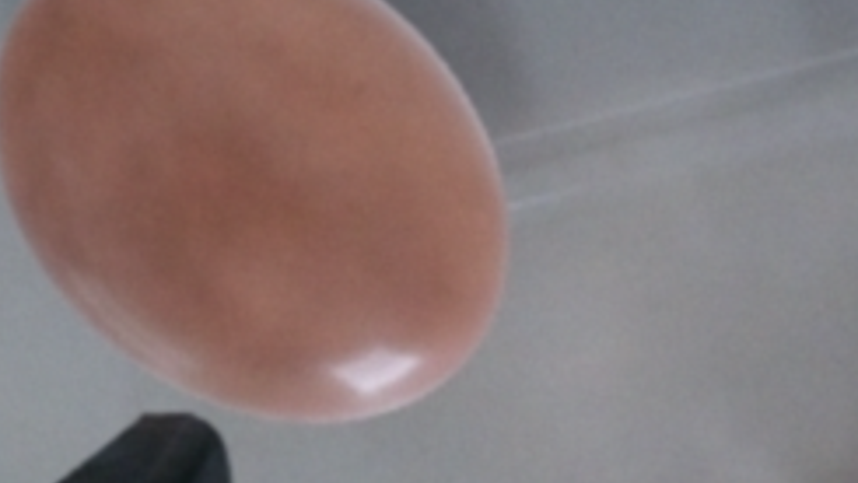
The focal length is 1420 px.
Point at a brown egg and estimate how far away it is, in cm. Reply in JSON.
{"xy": [169, 173], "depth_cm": 11.8}
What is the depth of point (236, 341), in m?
0.126
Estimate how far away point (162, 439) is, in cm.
8.6
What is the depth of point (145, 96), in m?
0.118
